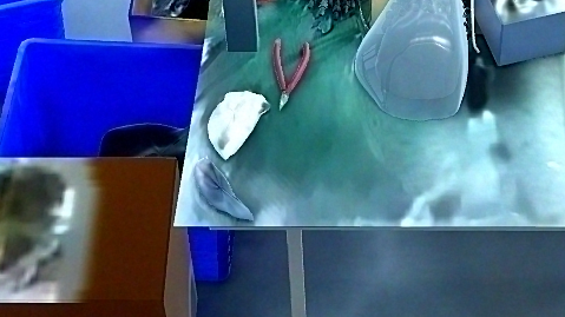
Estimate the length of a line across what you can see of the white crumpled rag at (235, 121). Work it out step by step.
Real size: about 8.2 cm
Opposite edges: (216, 107), (251, 133)
Size in pixels = sqrt((251 - 216)^2 + (133 - 107)^2) = 44 px
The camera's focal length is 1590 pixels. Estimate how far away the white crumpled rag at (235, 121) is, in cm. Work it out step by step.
Depth = focal length * real size / size in pixels = 1590 * 8.2 / 44 = 296.3 cm
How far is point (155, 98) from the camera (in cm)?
368.5
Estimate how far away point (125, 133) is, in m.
3.585
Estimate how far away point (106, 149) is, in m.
3.589
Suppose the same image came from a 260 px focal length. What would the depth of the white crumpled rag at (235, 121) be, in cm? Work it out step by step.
Depth = focal length * real size / size in pixels = 260 * 8.2 / 44 = 48.5 cm
